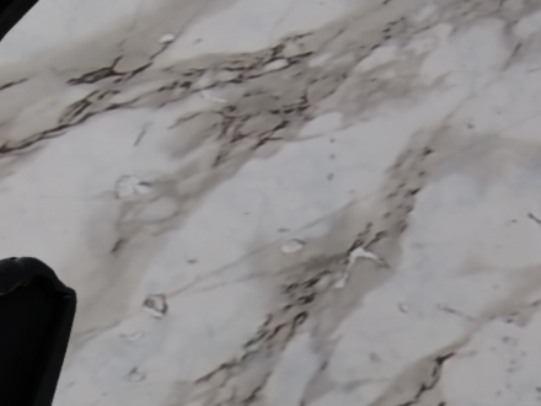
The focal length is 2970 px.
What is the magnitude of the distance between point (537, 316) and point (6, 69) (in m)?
0.187

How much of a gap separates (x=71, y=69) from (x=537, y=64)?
0.138 m

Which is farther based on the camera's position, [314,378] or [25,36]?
[25,36]

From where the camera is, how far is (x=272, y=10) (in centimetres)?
89.0

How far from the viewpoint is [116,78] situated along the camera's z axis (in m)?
0.878

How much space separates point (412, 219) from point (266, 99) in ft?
0.215

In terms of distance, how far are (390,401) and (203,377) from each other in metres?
0.051

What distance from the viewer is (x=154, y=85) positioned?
0.874 meters

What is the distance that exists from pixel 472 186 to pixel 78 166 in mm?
114

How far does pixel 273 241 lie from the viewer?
2.715ft

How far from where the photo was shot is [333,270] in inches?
32.22

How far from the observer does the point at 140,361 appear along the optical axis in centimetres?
80.4

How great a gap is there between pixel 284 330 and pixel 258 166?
6.2cm

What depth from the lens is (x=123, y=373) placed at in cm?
80.1

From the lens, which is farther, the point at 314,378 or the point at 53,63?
the point at 53,63

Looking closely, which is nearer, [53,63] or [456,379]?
[456,379]

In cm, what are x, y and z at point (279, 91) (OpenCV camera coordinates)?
(0.3, -3.2, 86.7)

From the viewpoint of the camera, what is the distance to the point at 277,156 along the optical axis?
0.849 meters

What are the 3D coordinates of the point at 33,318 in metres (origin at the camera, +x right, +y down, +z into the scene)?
(-0.039, 0.019, 0.486)

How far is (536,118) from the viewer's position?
2.784 ft

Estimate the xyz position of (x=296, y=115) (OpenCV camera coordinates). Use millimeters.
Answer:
(8, -25, 860)
